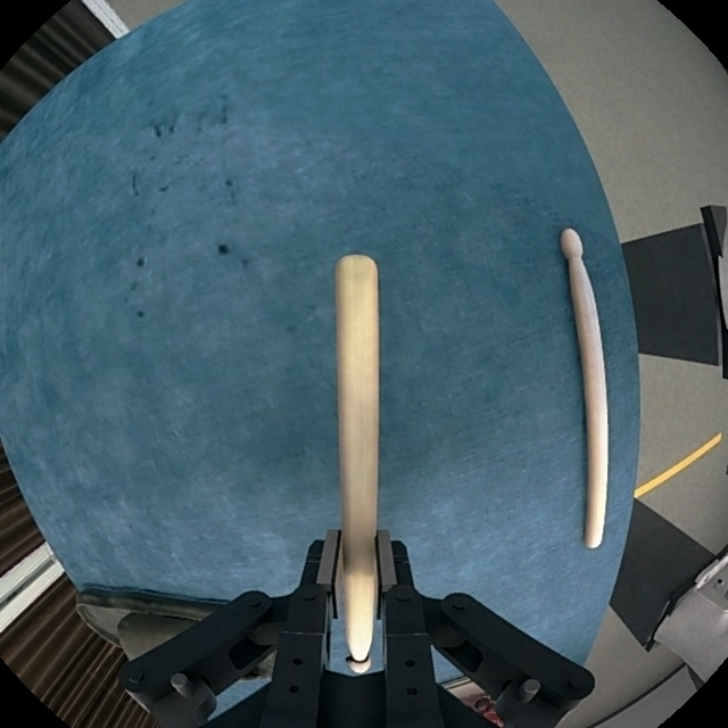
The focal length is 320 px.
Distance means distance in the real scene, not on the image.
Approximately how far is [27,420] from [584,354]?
0.448 m

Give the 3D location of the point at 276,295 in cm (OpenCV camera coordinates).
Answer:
(-4.7, -3.7, 16.7)

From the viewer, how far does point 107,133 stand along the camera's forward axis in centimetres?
14.8

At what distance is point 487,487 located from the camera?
0.597 feet

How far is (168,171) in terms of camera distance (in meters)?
0.156

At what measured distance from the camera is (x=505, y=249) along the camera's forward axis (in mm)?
163

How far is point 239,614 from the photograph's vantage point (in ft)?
0.243

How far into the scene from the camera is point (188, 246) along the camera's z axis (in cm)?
16.3

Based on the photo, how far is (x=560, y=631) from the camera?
207 millimetres

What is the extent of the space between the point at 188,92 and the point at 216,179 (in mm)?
91

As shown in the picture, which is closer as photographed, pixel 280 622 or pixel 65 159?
pixel 280 622

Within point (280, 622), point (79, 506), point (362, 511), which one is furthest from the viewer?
point (79, 506)

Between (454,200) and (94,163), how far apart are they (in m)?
0.267

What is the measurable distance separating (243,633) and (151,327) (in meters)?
0.173

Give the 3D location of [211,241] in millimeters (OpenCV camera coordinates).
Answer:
(-88, -71, 163)

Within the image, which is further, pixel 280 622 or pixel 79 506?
pixel 79 506

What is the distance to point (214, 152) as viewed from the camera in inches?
6.10
